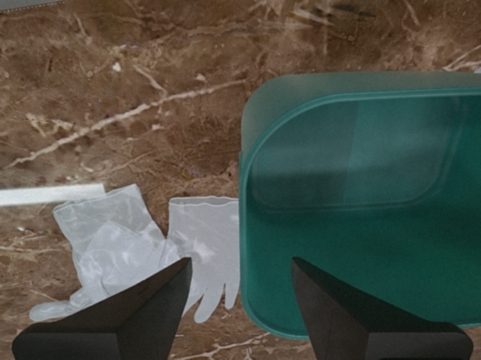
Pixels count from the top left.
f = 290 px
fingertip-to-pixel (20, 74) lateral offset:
left: 220 mm
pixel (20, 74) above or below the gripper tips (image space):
above
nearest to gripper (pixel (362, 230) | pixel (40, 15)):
pixel (362, 230)
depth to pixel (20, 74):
290 mm
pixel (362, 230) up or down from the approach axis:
down
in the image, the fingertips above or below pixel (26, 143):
below
